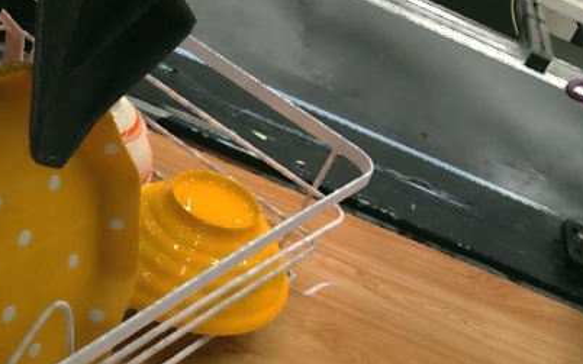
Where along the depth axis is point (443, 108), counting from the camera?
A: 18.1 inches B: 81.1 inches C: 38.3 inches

C: 38.3 inches

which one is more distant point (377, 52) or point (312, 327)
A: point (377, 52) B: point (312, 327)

A: point (377, 52)

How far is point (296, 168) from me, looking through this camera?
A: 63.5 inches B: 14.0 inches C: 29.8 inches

C: 29.8 inches

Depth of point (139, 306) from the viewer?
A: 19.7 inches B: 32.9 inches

A: 19.7 inches

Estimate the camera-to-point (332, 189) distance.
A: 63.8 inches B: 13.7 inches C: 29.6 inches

C: 29.6 inches

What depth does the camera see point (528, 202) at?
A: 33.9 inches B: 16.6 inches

A: 33.9 inches

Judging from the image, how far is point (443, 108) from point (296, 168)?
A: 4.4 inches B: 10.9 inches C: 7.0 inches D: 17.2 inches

B: 10.9 inches

